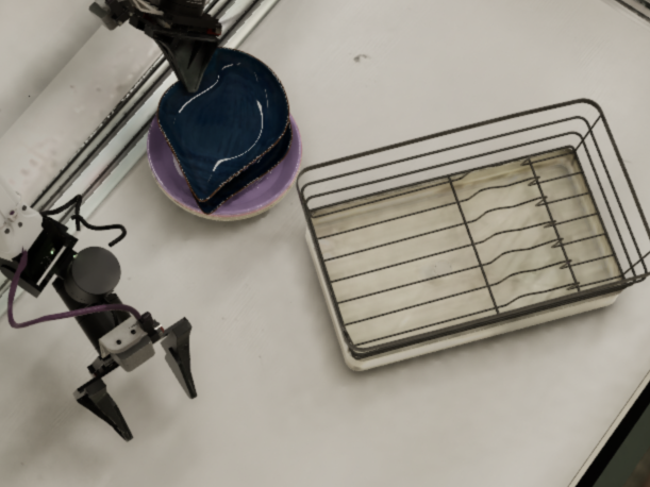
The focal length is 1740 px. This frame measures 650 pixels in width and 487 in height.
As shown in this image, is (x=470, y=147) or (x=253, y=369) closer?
(x=253, y=369)

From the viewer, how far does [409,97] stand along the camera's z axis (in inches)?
93.07

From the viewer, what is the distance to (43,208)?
2.289 m

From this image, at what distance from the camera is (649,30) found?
242.8cm

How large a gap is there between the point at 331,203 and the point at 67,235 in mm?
398

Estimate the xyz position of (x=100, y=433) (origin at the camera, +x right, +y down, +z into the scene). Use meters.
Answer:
(-0.278, 0.235, 2.152)

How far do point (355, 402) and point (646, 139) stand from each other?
55.0 centimetres

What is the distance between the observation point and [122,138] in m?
2.327

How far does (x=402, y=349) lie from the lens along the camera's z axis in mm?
2166

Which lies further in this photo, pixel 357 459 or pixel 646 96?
pixel 646 96

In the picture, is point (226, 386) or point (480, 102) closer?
point (226, 386)

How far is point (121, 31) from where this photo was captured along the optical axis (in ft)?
7.780

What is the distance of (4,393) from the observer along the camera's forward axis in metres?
2.165

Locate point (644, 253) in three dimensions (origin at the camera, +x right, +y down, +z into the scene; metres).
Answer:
(0.420, 0.013, 2.292)

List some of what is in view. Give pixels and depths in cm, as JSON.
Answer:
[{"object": "dark plate", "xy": [249, 107], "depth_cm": 222.6}]

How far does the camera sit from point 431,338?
2138 millimetres

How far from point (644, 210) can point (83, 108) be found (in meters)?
0.759

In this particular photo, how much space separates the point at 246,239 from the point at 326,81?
0.851ft
